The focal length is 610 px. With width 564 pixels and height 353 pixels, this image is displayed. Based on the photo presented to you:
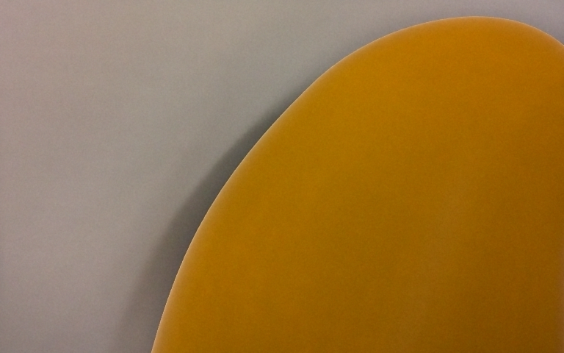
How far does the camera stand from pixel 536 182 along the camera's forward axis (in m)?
0.078

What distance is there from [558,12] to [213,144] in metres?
0.074

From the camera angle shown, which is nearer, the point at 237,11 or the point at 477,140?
the point at 477,140

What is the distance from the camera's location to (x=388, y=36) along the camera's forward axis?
3.51 inches

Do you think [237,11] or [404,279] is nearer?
[404,279]

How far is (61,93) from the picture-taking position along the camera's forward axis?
0.123m

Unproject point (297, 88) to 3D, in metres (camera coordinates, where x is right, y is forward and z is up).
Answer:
(0.003, 0.123, 0.018)

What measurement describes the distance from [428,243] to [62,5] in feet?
0.296

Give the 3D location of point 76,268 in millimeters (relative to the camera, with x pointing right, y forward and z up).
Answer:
(-42, 124, -19)

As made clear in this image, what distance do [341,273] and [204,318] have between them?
1.9 cm

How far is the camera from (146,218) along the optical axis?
0.123 metres

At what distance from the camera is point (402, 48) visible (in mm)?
84

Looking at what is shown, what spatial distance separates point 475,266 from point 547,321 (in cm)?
1.3

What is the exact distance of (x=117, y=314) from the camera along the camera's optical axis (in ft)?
0.406

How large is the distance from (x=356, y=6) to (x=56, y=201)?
72mm

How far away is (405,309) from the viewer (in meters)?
0.072

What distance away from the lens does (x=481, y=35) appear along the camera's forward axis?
8.4 centimetres

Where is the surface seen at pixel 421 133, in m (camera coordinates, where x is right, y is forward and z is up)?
(0.018, 0.077, 0.005)

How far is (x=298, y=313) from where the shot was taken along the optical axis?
7.3 centimetres

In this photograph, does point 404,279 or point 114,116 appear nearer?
point 404,279

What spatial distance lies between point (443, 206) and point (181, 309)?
0.122ft
